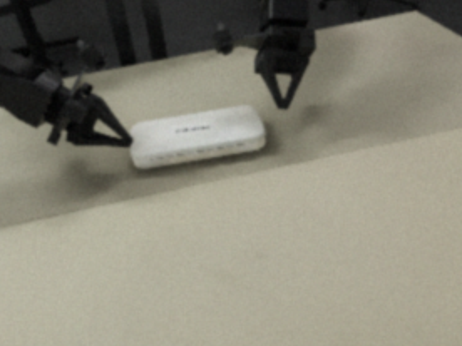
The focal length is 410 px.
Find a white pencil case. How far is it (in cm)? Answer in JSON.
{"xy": [220, 132], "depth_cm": 60.5}
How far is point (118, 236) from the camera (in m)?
0.512
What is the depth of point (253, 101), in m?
0.709
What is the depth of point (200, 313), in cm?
42.1
